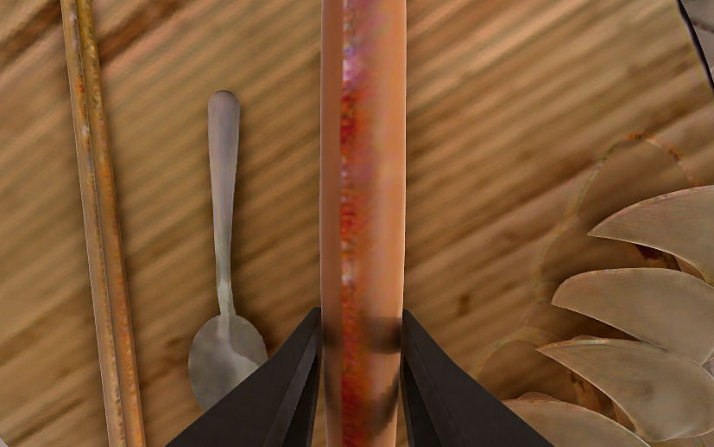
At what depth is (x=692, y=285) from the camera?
9.9cm

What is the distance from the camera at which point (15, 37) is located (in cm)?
10.8

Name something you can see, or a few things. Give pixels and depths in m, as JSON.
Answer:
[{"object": "dumpling", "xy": [699, 233], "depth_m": 0.096}, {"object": "metal spoon", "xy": [243, 347], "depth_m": 0.126}, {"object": "wooden chopsticks", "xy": [111, 378], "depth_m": 0.124}, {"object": "wooden chopstick", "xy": [93, 67], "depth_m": 0.107}]

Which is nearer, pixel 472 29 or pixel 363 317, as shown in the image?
pixel 363 317

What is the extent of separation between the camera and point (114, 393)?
125mm

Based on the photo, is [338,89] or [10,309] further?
[10,309]

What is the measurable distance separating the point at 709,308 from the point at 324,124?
13.6 centimetres

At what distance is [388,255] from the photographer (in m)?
0.082

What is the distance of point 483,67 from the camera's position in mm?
109

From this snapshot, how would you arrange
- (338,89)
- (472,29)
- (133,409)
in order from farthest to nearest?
(133,409) > (472,29) > (338,89)

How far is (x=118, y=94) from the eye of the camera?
4.36 inches

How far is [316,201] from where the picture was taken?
11.7cm

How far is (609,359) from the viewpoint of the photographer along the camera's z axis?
0.349 ft

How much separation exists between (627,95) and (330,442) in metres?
0.162

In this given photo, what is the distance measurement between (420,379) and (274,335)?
75 mm

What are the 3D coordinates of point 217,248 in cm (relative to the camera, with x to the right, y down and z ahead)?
(-5.5, 1.0, 11.2)

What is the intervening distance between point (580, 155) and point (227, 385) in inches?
6.78

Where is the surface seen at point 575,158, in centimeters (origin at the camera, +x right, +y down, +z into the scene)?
(8.4, -2.5, 11.4)
